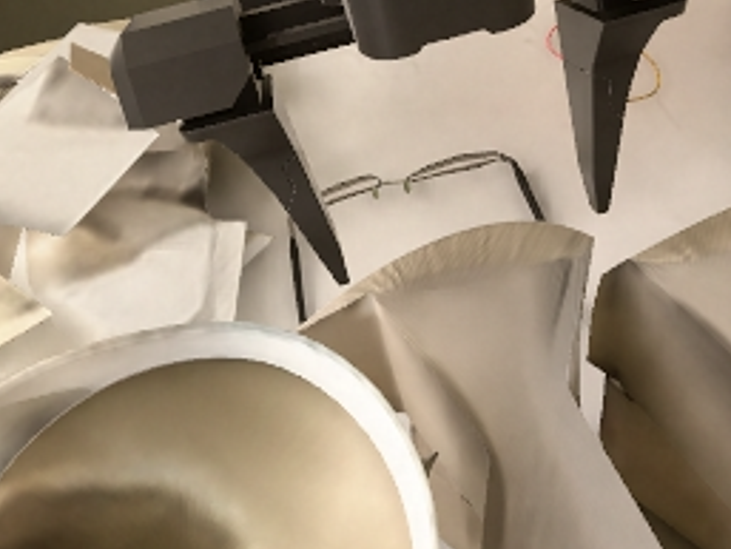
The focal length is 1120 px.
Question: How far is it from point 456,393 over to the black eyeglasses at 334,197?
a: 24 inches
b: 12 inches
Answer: b

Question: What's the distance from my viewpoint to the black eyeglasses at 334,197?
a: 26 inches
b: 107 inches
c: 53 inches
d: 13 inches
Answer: a

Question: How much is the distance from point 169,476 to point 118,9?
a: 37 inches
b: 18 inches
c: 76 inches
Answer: c

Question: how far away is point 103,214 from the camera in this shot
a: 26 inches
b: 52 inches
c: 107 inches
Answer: a

